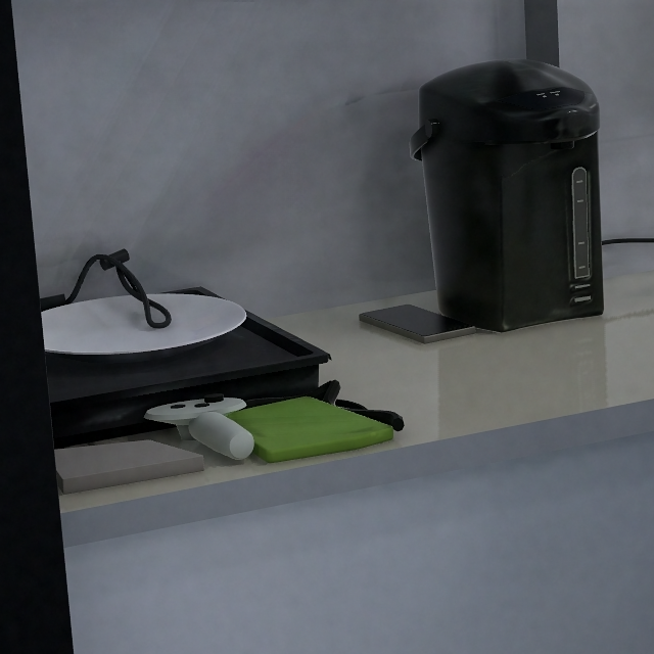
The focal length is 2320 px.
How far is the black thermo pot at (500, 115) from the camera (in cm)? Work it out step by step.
True span ≈ 32.9 cm
Edge pixels: (503, 59), (508, 331)
Span in the image = √((508 − 503)² + (331 − 59)²) = 272 px
Depth = focal length × true span / span in the image = 2320 × 32.9 / 272 = 280.6 cm
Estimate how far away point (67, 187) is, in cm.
284.7
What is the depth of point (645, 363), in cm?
262.5
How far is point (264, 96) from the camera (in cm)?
291.1
